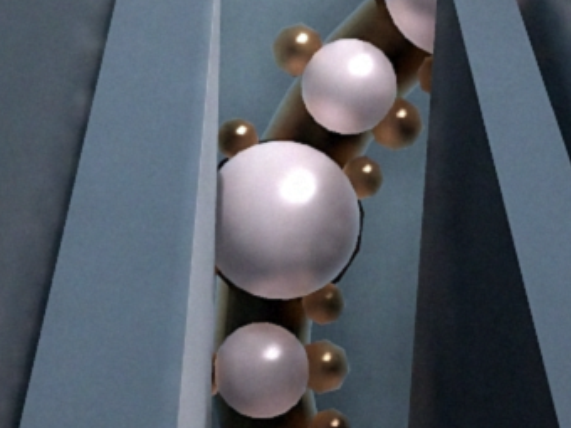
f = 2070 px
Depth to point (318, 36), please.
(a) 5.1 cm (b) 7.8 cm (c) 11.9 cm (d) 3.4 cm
b
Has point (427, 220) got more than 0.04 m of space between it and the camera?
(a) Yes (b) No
a
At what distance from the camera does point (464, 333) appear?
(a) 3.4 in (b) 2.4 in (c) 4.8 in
b
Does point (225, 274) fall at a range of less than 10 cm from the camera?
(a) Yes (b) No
a
